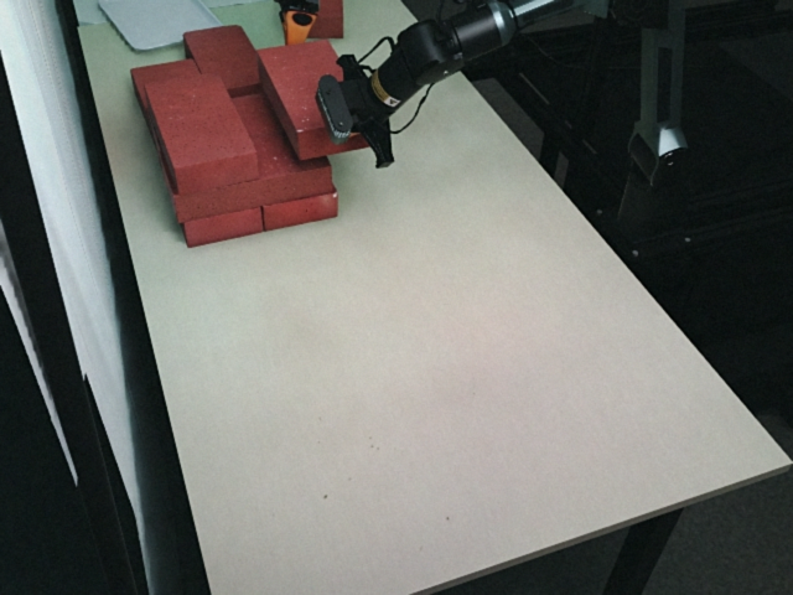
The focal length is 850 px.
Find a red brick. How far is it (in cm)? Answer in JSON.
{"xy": [212, 148], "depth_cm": 121.6}
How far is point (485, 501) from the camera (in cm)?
98.3
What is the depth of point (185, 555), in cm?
173.4
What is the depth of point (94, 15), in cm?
181.0
